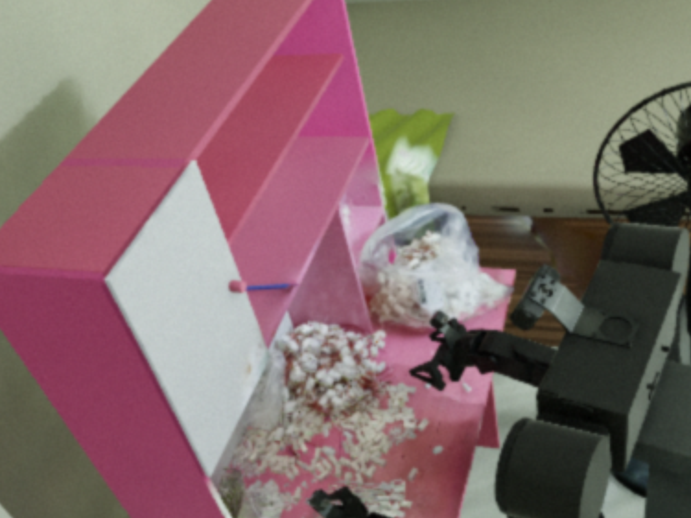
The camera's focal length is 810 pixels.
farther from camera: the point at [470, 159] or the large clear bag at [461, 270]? point at [470, 159]
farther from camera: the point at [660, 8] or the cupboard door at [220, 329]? point at [660, 8]
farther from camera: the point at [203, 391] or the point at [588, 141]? point at [588, 141]
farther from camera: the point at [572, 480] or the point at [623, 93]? point at [623, 93]
